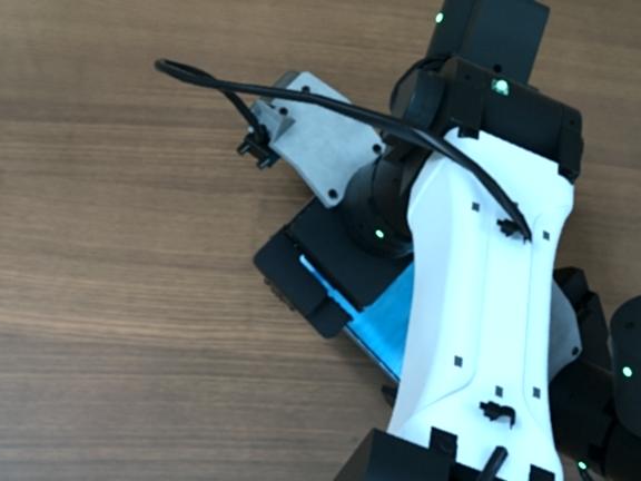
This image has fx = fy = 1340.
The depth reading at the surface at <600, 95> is 962 mm.
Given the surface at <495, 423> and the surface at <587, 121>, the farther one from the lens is the surface at <587, 121>.
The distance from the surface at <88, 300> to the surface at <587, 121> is 376 mm.
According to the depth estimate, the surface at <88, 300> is 827 mm from the camera.
